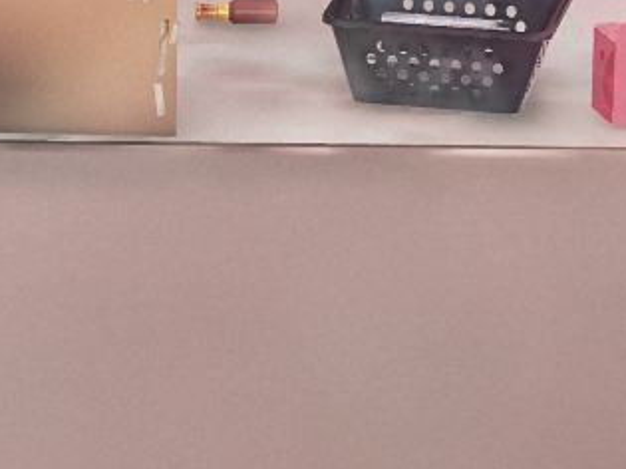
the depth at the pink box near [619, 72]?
3.62 metres
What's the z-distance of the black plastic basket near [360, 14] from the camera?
3.74 metres
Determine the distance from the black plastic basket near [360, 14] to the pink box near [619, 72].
0.21 metres
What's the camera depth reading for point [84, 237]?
3.60 metres
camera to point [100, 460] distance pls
3.65 metres
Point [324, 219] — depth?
3.60 metres
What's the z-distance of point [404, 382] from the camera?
3.64 metres
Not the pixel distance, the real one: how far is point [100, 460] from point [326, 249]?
0.21 metres
